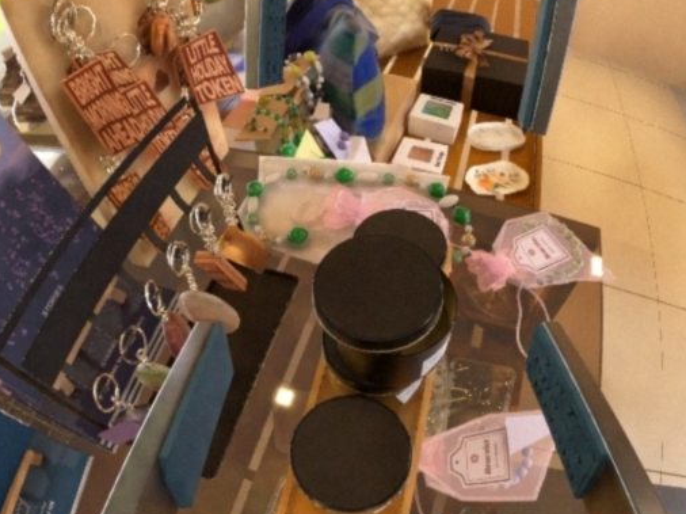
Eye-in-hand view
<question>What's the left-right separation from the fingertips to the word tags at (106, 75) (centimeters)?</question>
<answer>17.7 cm left.</answer>
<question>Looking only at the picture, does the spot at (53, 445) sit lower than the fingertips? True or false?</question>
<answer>True.</answer>
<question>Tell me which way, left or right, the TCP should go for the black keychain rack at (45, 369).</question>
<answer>Left.</answer>
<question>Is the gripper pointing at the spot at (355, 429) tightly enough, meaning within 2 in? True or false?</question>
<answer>False.</answer>
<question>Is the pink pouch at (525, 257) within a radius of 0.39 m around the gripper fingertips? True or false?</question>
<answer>True.</answer>
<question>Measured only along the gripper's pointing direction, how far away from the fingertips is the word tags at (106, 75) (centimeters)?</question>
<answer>17.6 cm.</answer>
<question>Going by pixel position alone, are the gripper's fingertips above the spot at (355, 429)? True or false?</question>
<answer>True.</answer>
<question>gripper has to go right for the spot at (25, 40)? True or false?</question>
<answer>False.</answer>
